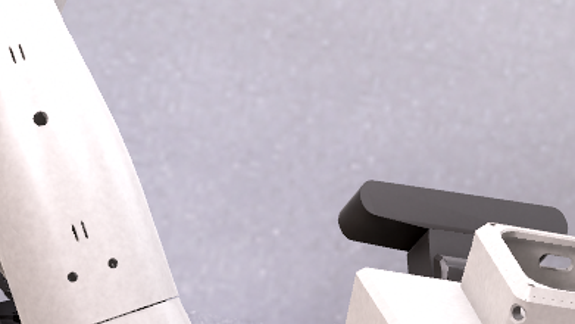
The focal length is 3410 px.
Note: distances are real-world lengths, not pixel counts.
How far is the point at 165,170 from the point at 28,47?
1013 mm

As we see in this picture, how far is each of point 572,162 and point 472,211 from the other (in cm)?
90.3

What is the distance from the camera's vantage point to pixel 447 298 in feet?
7.742

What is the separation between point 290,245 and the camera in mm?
3476

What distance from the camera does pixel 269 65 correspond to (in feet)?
11.301

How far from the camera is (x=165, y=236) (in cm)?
345.9

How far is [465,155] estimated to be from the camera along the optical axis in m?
3.482

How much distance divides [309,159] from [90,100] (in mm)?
1027

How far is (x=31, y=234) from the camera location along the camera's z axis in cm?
242.5

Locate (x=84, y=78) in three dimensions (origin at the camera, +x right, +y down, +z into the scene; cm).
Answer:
(-14.6, -6.0, 245.8)

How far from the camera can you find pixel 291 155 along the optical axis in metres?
3.461

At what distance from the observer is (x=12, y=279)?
8.038ft

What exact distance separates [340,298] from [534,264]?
1104mm

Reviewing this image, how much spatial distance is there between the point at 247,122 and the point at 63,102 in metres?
1.023

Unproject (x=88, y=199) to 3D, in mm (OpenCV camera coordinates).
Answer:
(-141, 27, 2424)

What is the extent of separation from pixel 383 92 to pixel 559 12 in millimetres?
198

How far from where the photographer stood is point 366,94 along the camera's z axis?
346.1cm

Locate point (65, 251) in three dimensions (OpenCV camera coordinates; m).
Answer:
(-0.157, 0.063, 2.419)
